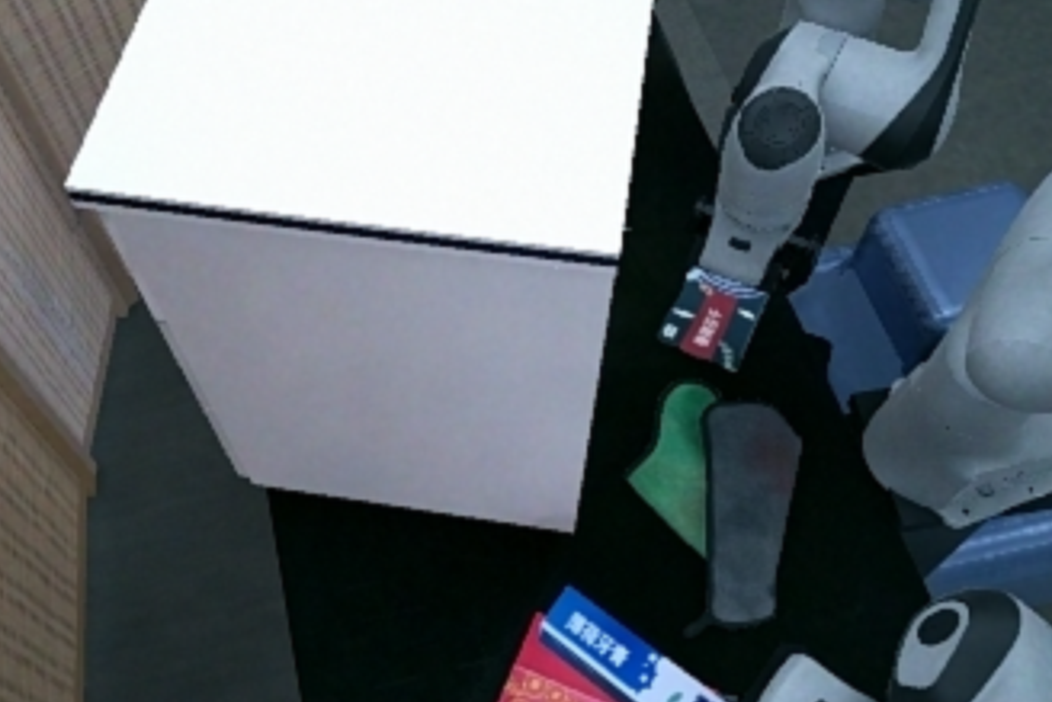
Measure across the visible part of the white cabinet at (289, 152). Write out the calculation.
Actual span ~ 39.4 cm
Opposite edges: (93, 123), (624, 203)
Apparent span = sqrt((624 - 93)**2 + (203 - 123)**2) = 537 px
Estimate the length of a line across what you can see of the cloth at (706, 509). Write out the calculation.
Actual span ~ 15.2 cm
Opposite edges: (648, 500), (785, 523)
Apparent span = sqrt((785 - 648)**2 + (523 - 500)**2) = 139 px
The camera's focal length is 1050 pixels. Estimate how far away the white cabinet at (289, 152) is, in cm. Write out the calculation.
Depth = focal length * actual span / apparent span = 1050 * 39.4 / 537 = 77.0 cm
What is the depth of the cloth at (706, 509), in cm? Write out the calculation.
Depth = focal length * actual span / apparent span = 1050 * 15.2 / 139 = 114.8 cm
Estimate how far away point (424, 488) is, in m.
1.13
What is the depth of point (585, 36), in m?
0.79
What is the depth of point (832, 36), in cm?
94.5
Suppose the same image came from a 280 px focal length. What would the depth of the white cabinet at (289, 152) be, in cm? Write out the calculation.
Depth = focal length * actual span / apparent span = 280 * 39.4 / 537 = 20.5 cm
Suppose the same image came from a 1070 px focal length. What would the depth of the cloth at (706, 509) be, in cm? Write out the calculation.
Depth = focal length * actual span / apparent span = 1070 * 15.2 / 139 = 117.0 cm
